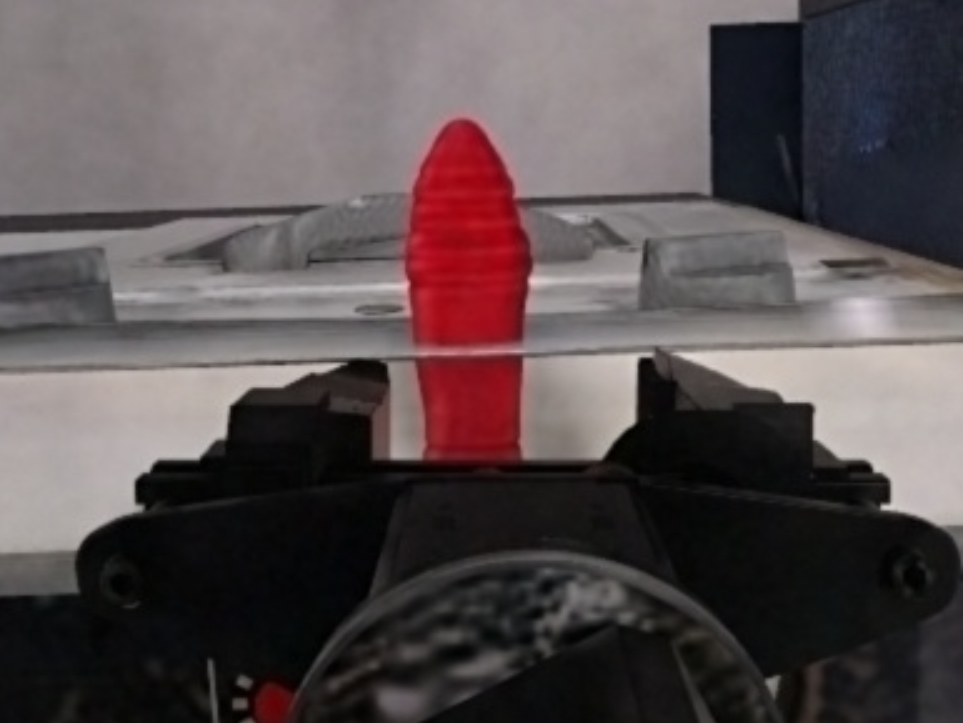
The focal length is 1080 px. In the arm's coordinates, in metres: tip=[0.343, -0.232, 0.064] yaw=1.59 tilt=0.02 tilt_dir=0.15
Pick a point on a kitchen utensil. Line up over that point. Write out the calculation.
Kitchen utensil: pixel (481, 273)
Spot straight below the gripper: (509, 403)
Gap right in the image ≈ -0.006 m
Gap up in the image ≈ 0.025 m
Image right, in the arm's axes = (cos(yaw), sin(yaw)) = (cos(1.59), sin(1.59)) = (-0.019, 1.000)
Image up, in the arm's axes = (-sin(yaw), cos(yaw)) = (-1.000, -0.019)
Move = gap right × image right + gap up × image up = -0.006 × (-0.019, 1.000) + 0.025 × (-1.000, -0.019) = (-0.025, -0.006) m
New position = tip + move = (0.343, -0.232) + (-0.025, -0.006) = (0.318, -0.238) m
Distance to move = √((-0.025)² + (-0.006)²) = 0.026 m
Lined up before moving (within 0.02 m)? 0.026 ≥ 0.02, so no
